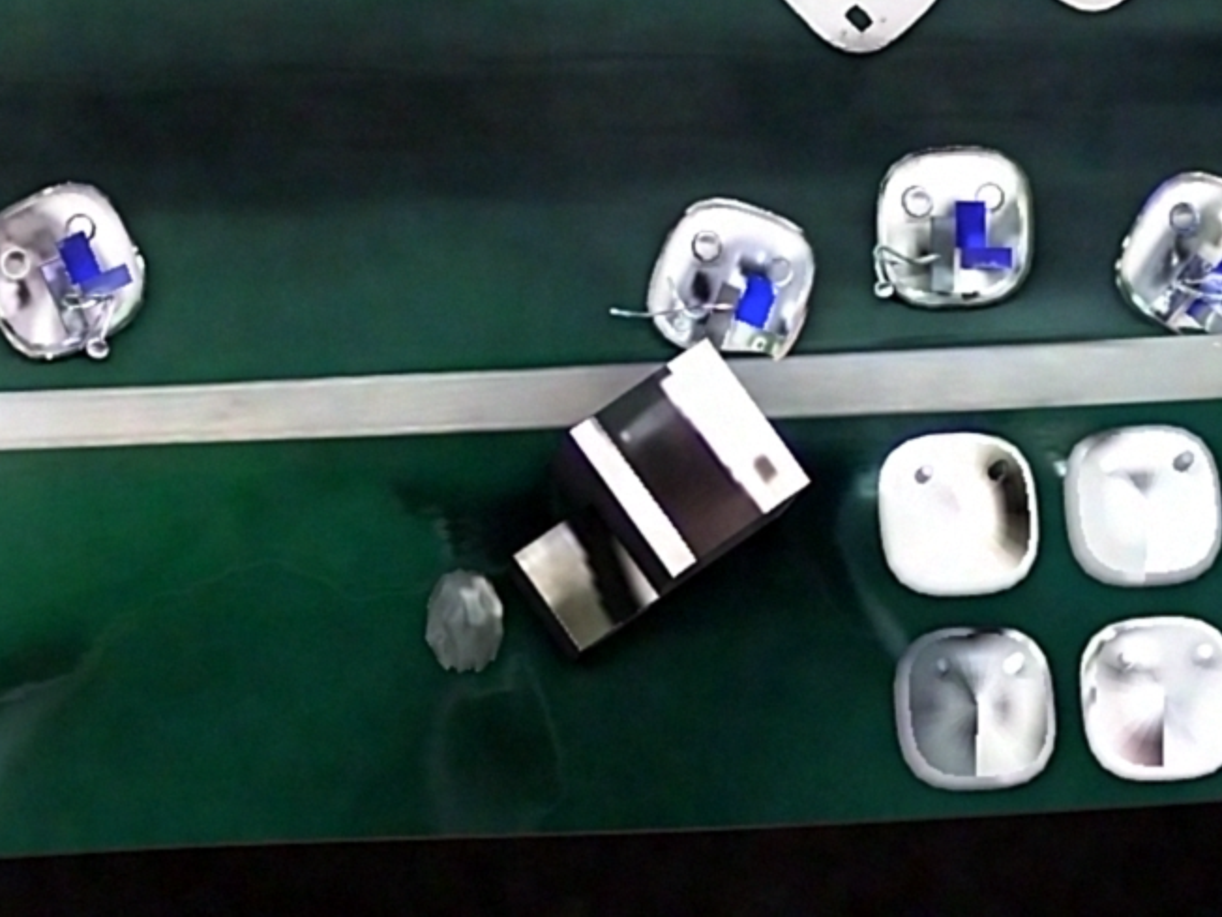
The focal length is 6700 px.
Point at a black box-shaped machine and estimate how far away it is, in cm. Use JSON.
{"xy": [641, 473], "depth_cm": 447.8}
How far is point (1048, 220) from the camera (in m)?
4.704
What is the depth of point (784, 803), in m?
4.582
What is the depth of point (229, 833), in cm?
454.7
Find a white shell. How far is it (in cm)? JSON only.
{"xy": [975, 713], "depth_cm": 459.0}
